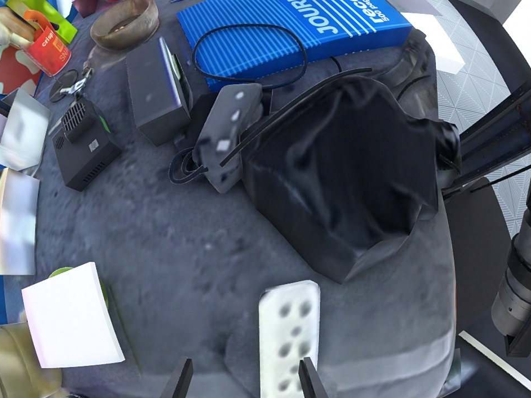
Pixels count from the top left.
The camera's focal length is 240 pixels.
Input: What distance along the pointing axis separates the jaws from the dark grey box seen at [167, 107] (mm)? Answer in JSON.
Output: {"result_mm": 77}
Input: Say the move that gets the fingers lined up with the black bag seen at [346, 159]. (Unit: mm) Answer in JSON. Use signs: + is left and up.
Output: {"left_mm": -73, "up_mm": 135}
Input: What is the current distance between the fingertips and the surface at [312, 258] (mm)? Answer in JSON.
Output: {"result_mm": 101}
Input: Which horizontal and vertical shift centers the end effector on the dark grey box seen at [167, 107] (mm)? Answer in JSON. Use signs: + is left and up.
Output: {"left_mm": 71, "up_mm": 188}
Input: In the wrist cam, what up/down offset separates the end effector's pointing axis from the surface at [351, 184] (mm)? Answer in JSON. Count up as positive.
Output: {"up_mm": 117}
